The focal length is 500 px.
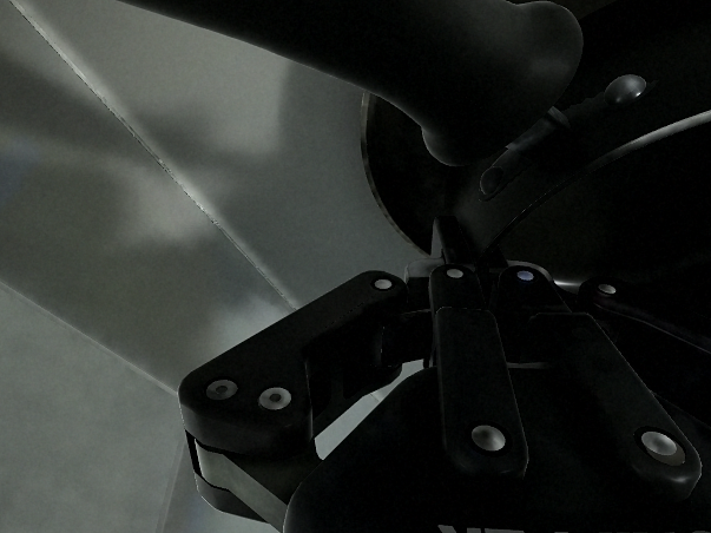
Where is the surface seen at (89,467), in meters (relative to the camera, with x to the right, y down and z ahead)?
(-0.101, 0.076, 0.189)

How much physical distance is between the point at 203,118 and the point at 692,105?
202mm

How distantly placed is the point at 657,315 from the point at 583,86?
58 millimetres

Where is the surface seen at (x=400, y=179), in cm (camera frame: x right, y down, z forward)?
(2.1, -4.1, 23.7)

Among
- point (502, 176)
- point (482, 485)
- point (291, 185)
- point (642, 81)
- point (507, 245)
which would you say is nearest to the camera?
point (482, 485)

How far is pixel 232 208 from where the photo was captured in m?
0.286

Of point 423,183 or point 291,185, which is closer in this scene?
point 423,183

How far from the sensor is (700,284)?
0.216 m

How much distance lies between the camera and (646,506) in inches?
2.76

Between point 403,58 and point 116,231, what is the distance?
0.186 meters

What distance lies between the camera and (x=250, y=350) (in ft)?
0.315

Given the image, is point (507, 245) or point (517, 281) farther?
point (507, 245)

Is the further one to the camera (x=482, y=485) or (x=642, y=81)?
(x=642, y=81)

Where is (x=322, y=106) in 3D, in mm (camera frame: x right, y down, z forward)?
(-15, -74, 233)

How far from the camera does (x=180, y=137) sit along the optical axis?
9.80 inches

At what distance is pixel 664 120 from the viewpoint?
10.3cm

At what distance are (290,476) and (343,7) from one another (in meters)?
0.071

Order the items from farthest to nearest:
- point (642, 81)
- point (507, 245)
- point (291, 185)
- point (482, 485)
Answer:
point (291, 185), point (507, 245), point (642, 81), point (482, 485)

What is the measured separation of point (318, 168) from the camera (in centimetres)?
26.1

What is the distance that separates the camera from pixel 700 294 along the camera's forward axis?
0.214 meters

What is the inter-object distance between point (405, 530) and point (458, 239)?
0.308 ft

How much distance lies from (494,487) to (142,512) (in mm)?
188

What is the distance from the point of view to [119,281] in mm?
218
